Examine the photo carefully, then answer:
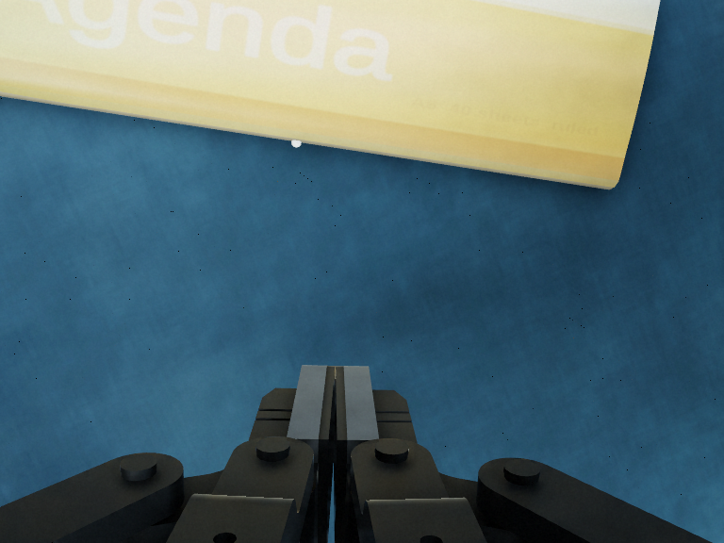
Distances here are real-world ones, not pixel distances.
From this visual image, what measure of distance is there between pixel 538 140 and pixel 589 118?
0.058ft

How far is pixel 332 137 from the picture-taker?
0.23 metres

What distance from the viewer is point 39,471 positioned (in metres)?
0.23

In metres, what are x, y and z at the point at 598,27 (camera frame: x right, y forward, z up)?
(0.073, 0.235, 0.075)

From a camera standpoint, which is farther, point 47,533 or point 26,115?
point 26,115

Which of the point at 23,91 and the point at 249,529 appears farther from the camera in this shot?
the point at 23,91

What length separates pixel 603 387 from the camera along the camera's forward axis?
0.26 metres

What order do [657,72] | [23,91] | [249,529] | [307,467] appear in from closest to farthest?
[249,529]
[307,467]
[23,91]
[657,72]

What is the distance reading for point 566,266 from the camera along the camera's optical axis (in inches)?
10.10

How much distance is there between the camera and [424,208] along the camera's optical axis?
246 mm

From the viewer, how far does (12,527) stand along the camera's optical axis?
0.09 metres

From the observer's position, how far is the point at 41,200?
0.23 m

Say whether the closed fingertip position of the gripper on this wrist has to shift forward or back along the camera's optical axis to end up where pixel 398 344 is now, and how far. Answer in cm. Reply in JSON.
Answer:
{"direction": "forward", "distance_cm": 9.8}

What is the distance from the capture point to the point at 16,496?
0.23 meters

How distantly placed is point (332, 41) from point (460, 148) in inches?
2.02

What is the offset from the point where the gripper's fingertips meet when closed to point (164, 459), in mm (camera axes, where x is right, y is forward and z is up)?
(-23, -42, 3)

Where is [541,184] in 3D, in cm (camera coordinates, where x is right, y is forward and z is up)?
(5.9, 25.2, 2.9)

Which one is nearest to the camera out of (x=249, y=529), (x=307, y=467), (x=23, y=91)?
(x=249, y=529)

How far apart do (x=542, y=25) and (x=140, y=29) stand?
0.12 metres

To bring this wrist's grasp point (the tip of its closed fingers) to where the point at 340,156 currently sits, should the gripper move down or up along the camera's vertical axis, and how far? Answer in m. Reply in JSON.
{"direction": "up", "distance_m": 0.066}

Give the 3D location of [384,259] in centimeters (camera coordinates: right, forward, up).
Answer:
(0.7, 24.5, 0.4)

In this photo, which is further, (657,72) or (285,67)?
(657,72)

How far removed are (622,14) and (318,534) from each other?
0.19 metres

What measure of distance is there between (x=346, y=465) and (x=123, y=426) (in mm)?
138

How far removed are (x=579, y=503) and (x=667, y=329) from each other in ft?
0.60

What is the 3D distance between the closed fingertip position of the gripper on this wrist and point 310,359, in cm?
9.4

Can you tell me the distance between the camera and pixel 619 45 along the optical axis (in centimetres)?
23.8
